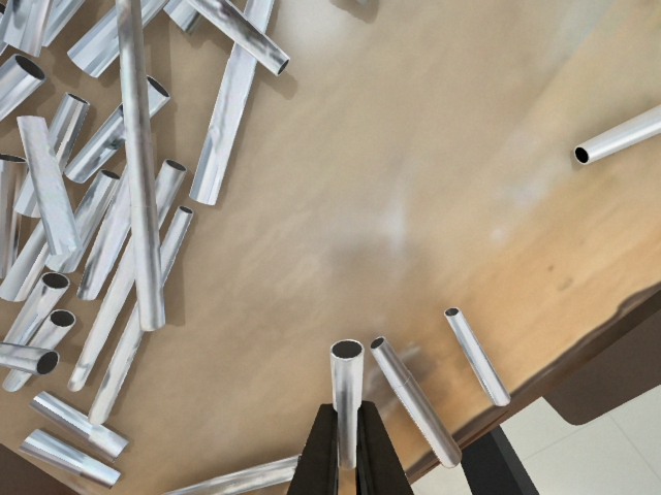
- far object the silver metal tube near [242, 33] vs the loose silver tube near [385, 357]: loose silver tube
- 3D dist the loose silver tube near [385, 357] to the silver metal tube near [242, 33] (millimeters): 107
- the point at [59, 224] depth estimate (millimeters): 95
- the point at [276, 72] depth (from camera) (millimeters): 86
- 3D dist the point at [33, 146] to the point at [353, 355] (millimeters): 108
